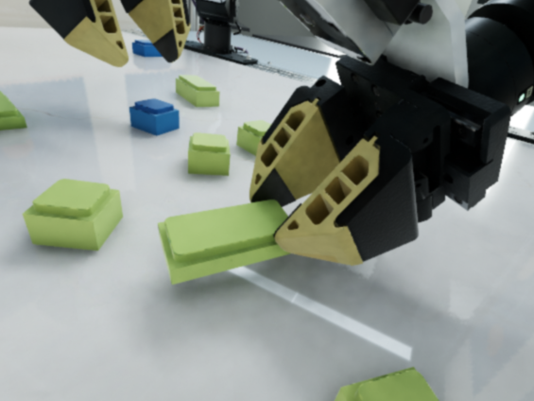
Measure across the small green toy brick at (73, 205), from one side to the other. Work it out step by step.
Actual size: about 3.7 cm
Edge pixels: (69, 247), (76, 179)
Size in the image = sqrt((76 - 69)^2 + (247 - 179)^2) = 68 px
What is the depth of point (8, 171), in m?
0.210
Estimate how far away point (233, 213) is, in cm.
15.7
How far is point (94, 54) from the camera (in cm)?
24.4
